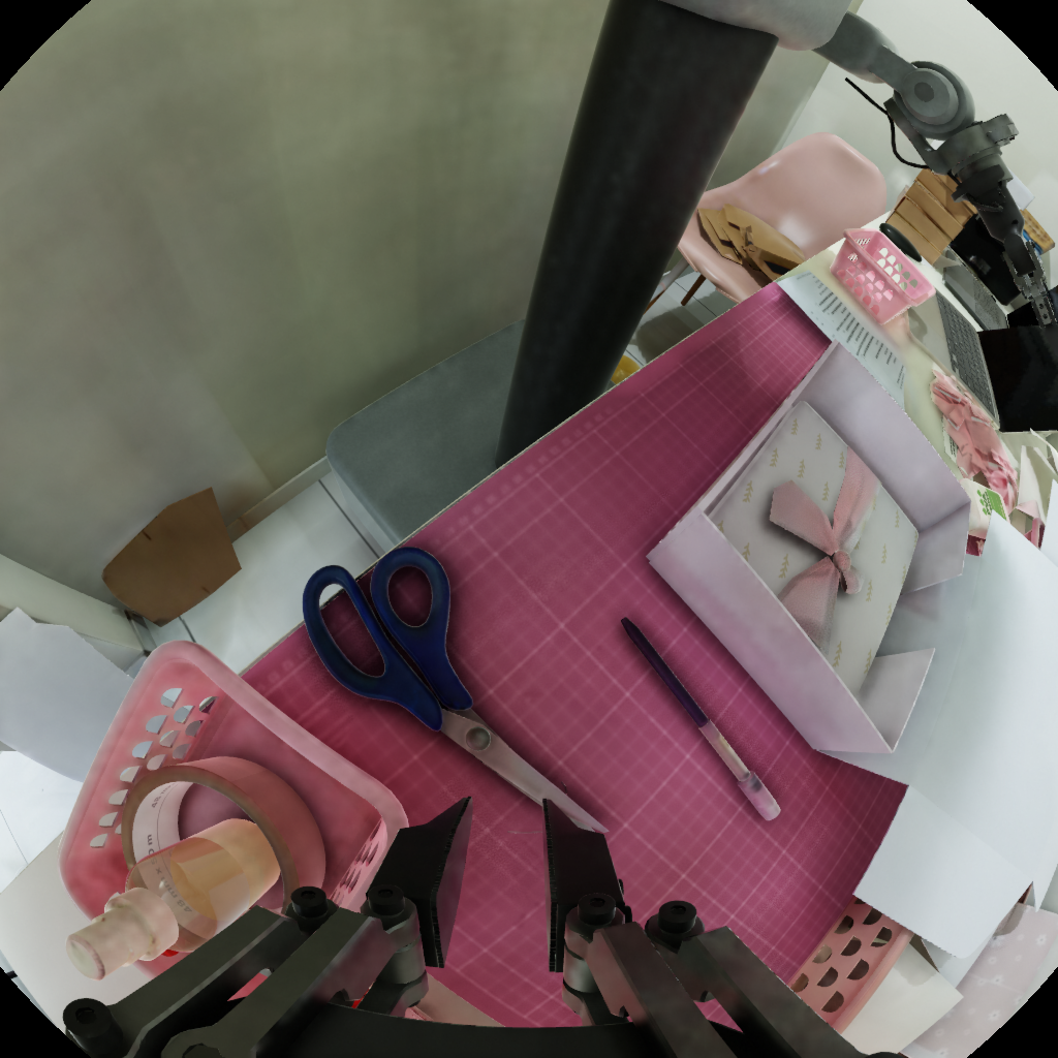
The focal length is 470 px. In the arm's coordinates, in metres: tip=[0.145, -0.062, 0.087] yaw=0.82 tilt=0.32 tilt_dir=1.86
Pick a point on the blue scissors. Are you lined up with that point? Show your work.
Blue scissors: at (461, 722)
Going straight down, the gripper lands at: (484, 766)
Offset right in the image ~ -0.011 m
Offset up in the image ~ 0.022 m
Image right, in the arm's axes = (cos(yaw), sin(yaw)) = (cos(0.82), sin(0.82)) = (0.682, 0.731)
Image up, in the arm's axes = (-sin(yaw), cos(yaw)) = (-0.731, 0.682)
Move = offset right * image right + offset up * image up = -0.011 * (0.682, 0.731) + 0.022 * (-0.731, 0.682) = (-0.024, 0.007) m
Target = tip + move = (0.145, -0.062) + (-0.024, 0.007) = (0.121, -0.055) m
Length of the move = sqrt((-0.024)**2 + 0.007**2) = 0.025 m
Lined up (within 0.02 m)? 0.025 >= 0.02, so no
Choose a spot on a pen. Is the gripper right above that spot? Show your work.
Pen: at (656, 659)
Going straight down, the gripper lands at: (484, 766)
Offset right in the image ~ 0.089 m
Offset up in the image ~ 0.053 m
Image right, in the arm's axes = (cos(yaw), sin(yaw)) = (cos(0.82), sin(0.82)) = (0.682, 0.731)
Image up, in the arm's axes = (-sin(yaw), cos(yaw)) = (-0.731, 0.682)
Move = offset right * image right + offset up * image up = 0.089 * (0.682, 0.731) + 0.053 * (-0.731, 0.682) = (0.022, 0.101) m
Target = tip + move = (0.145, -0.062) + (0.022, 0.101) = (0.167, 0.039) m
Length of the move = sqrt(0.022**2 + 0.101**2) = 0.103 m
Lined up (within 0.02 m)? 0.103 >= 0.02, so no
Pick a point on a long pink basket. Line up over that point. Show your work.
Long pink basket: at (838, 943)
Going straight down, the gripper lands at: (484, 766)
Offset right in the image ~ 0.218 m
Offset up in the image ~ -0.153 m
Image right, in the arm's axes = (cos(yaw), sin(yaw)) = (cos(0.82), sin(0.82)) = (0.682, 0.731)
Image up, in the arm's axes = (-sin(yaw), cos(yaw)) = (-0.731, 0.682)
Move = offset right * image right + offset up * image up = 0.218 * (0.682, 0.731) + (-0.153) * (-0.731, 0.682) = (0.261, 0.055) m
Target = tip + move = (0.145, -0.062) + (0.261, 0.055) = (0.406, -0.007) m
Length of the move = sqrt(0.261**2 + 0.055**2) = 0.267 m
Already lined up (within 0.02 m)? 0.267 >= 0.02, so no
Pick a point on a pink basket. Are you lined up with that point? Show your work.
Pink basket: at (358, 810)
Going straight down, the gripper lands at: (484, 766)
Offset right in the image ~ -0.061 m
Offset up in the image ~ -0.025 m
Image right, in the arm's axes = (cos(yaw), sin(yaw)) = (cos(0.82), sin(0.82)) = (0.682, 0.731)
Image up, in the arm's axes = (-sin(yaw), cos(yaw)) = (-0.731, 0.682)
Move = offset right * image right + offset up * image up = -0.061 * (0.682, 0.731) + (-0.025) * (-0.731, 0.682) = (-0.023, -0.062) m
Target = tip + move = (0.145, -0.062) + (-0.023, -0.062) = (0.122, -0.124) m
Length of the move = sqrt((-0.023)**2 + (-0.062)**2) = 0.066 m
Lined up (within 0.02 m)? 0.066 >= 0.02, so no
